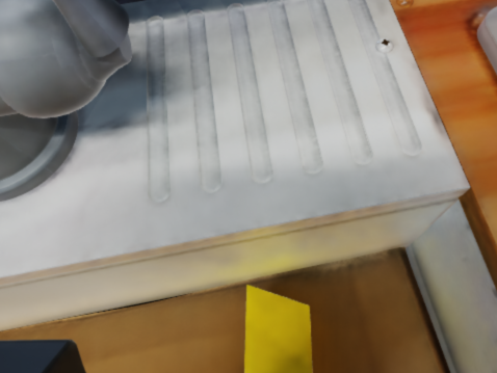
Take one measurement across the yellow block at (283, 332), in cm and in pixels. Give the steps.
True span ≈ 2.7 cm
Endpoints: (245, 332), (310, 332)
Span in pixels = 310 - 245 = 65 px
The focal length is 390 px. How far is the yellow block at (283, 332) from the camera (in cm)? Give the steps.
Distance = focal length · true span / span in pixels = 390 · 2.7 / 65 = 16.2 cm
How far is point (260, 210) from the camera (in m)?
0.133
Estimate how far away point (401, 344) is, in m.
0.188
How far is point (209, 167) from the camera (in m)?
0.142
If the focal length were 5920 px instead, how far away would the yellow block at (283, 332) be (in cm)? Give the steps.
Distance = focal length · true span / span in pixels = 5920 · 2.7 / 65 = 245.9 cm
